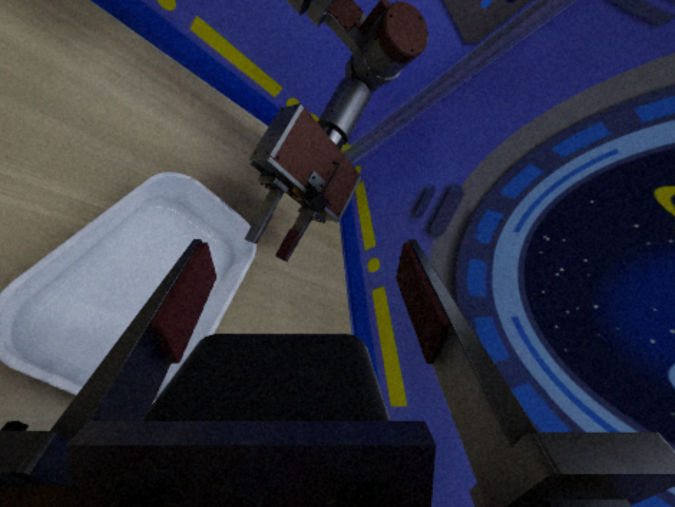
[INFO] more remote of point (70, 90) and point (5, 360): Point (70, 90)
[INFO] more remote of point (351, 174) and point (198, 290): Point (351, 174)
[INFO] more remote of point (165, 83) and point (111, 285): Point (165, 83)
[INFO] point (13, 58) depth (from camera): 26.6 centimeters
[INFO] measured distance point (13, 58) to point (111, 285): 31.5 centimeters
